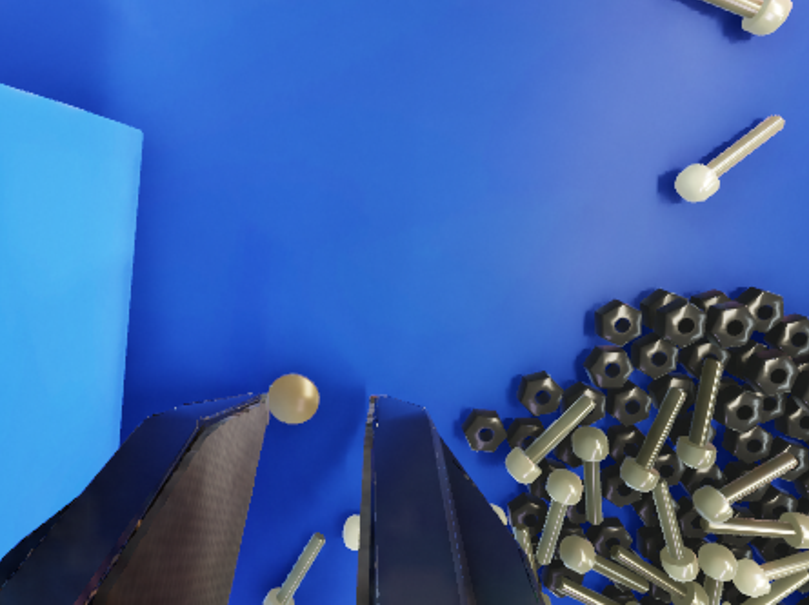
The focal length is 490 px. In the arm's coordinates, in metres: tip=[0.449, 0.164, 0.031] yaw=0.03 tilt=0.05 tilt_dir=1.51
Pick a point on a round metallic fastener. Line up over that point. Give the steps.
Round metallic fastener: pixel (304, 396)
Spot straight below the gripper: (317, 396)
Error right in the image ≈ -0.003 m
Error up in the image ≈ 0.000 m
Image right, in the arm's axes = (cos(yaw), sin(yaw)) = (cos(0.03), sin(0.03)) = (1.000, 0.030)
Image up, in the arm's axes = (-sin(yaw), cos(yaw)) = (-0.030, 1.000)
Move = error right · image right + error up · image up = -0.003 · (1.000, 0.030) + 0.000 · (-0.030, 1.000) = (-0.003, 0.000) m
New position = tip + move = (0.449, 0.164) + (-0.003, 0.000) = (0.446, 0.164) m
Distance to move = √((-0.003)² + 0.000²) = 0.003 m
Lined up before moving (within 0.02 m)? 0.003 < 0.02, so yes
